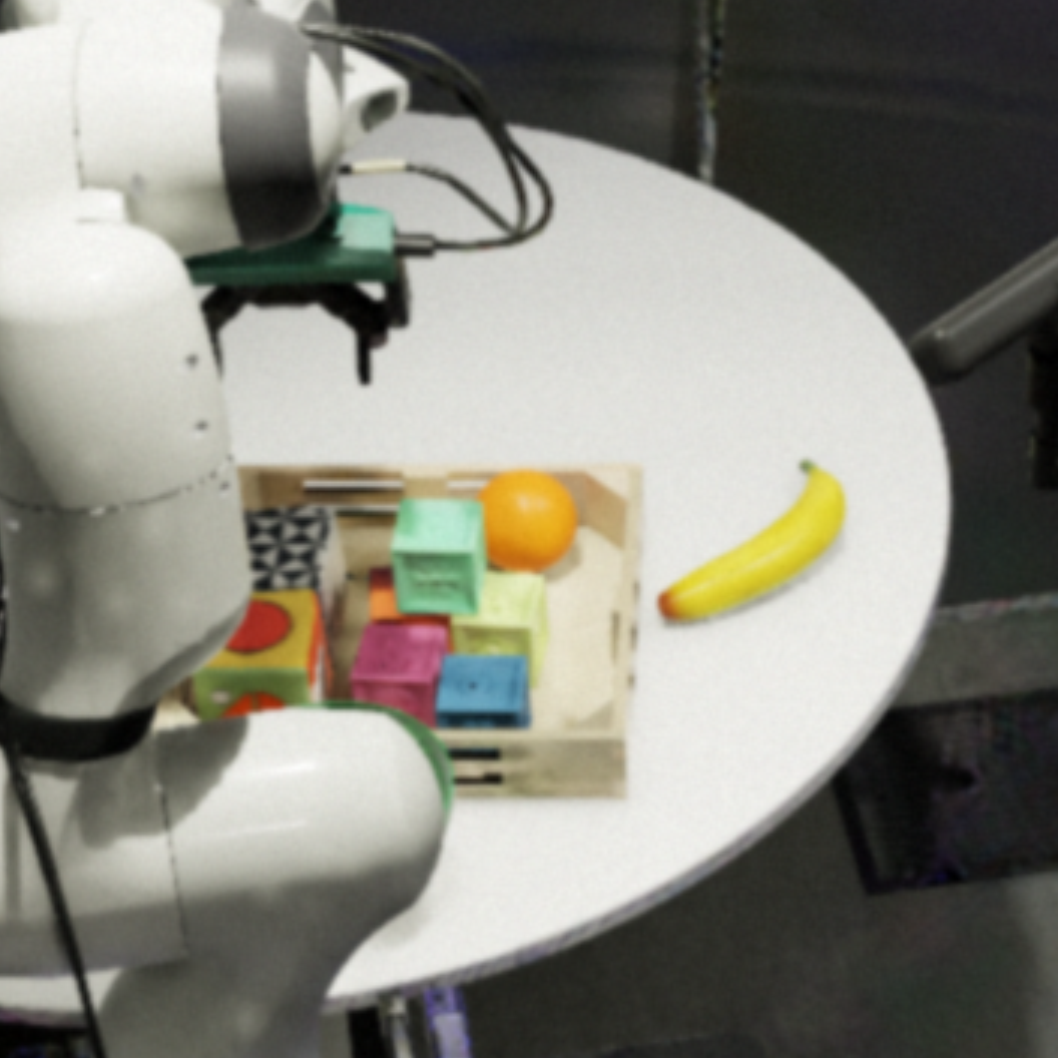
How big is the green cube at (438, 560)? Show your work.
True size ≈ 7.4 cm
Edge pixels: (438, 499), (438, 613)
Size in the image = 613 - 499 = 114 px
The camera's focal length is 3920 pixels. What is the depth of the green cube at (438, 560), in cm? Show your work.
Distance from the camera = focal length · true size / size in the image = 3920 · 7.4 / 114 = 254.5 cm
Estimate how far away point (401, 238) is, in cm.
223.4
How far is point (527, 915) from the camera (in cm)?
240.9
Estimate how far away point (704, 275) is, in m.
2.903
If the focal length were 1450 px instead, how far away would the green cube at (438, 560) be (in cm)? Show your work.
Distance from the camera = focal length · true size / size in the image = 1450 · 7.4 / 114 = 94.1 cm
